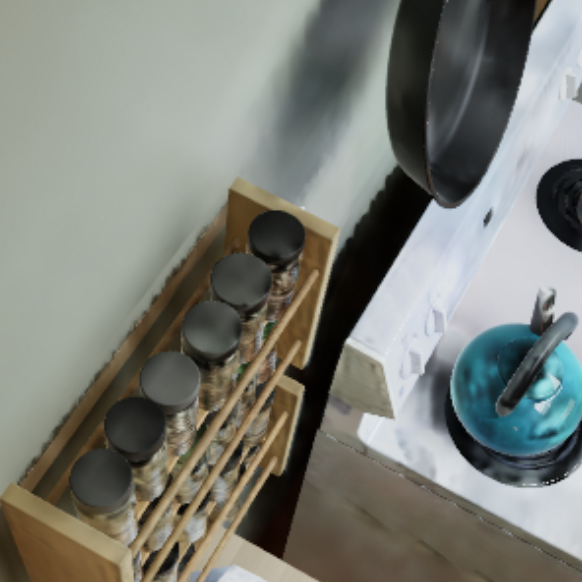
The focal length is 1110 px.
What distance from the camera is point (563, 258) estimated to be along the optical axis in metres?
1.779

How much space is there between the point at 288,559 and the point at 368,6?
1351 mm

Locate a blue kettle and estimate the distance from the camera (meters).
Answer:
[500, 417], 1.517 meters

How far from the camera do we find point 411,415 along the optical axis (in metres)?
1.612

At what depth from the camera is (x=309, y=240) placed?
2.996 feet

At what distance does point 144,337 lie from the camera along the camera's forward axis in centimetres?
89.7

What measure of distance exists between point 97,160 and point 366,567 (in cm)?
145.7

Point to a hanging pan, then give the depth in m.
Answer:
[472,103], 1.076 m

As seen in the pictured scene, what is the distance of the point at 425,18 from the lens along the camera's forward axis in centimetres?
84.7

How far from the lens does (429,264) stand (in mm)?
1460

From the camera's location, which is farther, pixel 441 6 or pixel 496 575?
pixel 496 575

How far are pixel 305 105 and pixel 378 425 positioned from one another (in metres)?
0.697

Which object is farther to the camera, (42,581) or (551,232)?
(551,232)

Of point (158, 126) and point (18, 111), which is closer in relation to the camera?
point (18, 111)

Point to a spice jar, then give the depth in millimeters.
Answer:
[142,437], 778 millimeters

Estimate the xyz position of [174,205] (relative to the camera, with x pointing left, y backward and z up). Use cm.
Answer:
(8.4, -80.7, 6.2)

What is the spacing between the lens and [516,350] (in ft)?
5.050

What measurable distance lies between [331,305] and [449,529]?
1.281 feet

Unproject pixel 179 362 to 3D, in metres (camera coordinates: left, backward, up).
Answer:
(0.081, -0.812, -0.052)

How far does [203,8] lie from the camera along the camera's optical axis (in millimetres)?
681
